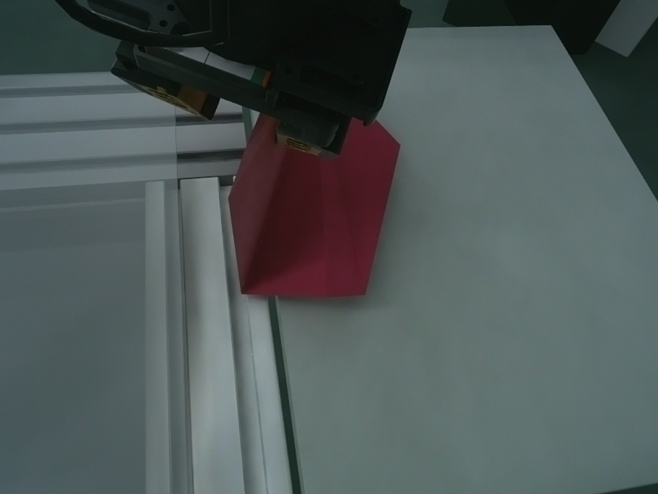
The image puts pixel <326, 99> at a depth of six inches.
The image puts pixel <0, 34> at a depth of fifty-five inches.
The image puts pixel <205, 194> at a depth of twelve inches.
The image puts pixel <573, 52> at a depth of seventeen inches.
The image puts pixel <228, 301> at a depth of ten inches.
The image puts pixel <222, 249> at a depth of eleven inches.
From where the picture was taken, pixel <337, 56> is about seven inches away.
